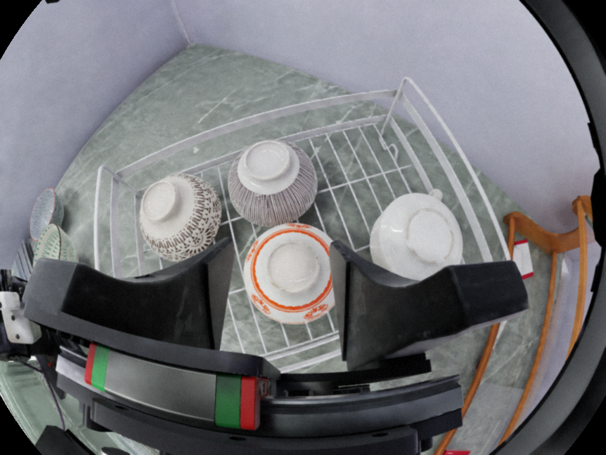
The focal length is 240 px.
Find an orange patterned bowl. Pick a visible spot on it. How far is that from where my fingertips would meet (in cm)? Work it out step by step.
Where the fingertips would meet: at (281, 236), depth ≈ 14.4 cm
Orange patterned bowl: at (294, 267), depth ≈ 20.9 cm
Ahead = object depth − fingertip depth = 20.9 − 14.4 = 6.5 cm
Right of the fingertips ≈ 0.5 cm
Down from the fingertips ≈ 3.0 cm
Straight-line distance = √(ahead² + right² + down²) = √(6.5² + 0.5² + 3.0²) = 7.2 cm
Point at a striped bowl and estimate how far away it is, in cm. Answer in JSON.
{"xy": [273, 192], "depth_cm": 24.4}
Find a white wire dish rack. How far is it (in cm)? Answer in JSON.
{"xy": [324, 103], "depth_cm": 26.6}
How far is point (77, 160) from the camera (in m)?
0.38
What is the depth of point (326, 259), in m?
0.22
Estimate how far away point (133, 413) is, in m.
0.02
